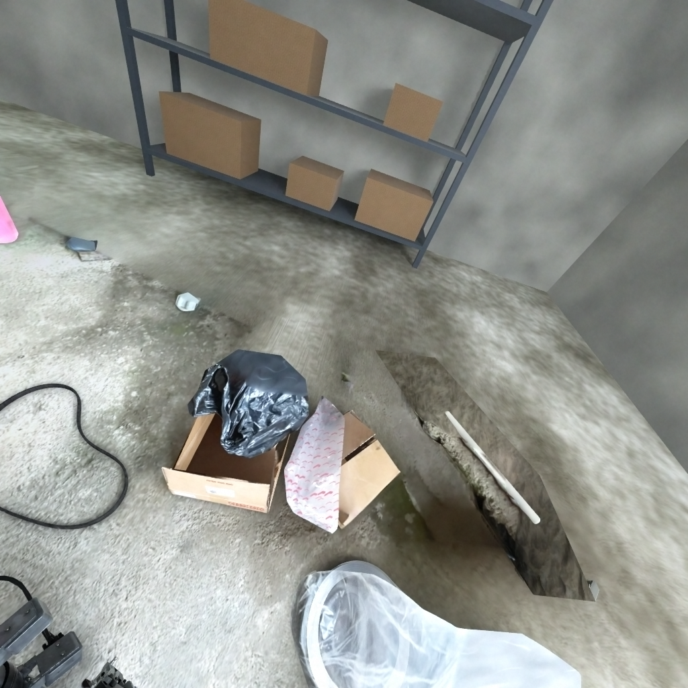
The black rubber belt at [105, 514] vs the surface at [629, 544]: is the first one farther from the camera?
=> No
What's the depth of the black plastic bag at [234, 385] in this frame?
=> 774 mm
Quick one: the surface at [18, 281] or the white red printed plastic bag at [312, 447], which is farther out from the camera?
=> The surface at [18, 281]
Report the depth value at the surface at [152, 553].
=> 656 mm
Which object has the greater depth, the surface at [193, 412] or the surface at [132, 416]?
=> The surface at [132, 416]
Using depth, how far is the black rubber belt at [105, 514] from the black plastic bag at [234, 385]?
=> 413 mm
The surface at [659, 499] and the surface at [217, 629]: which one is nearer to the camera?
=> The surface at [217, 629]
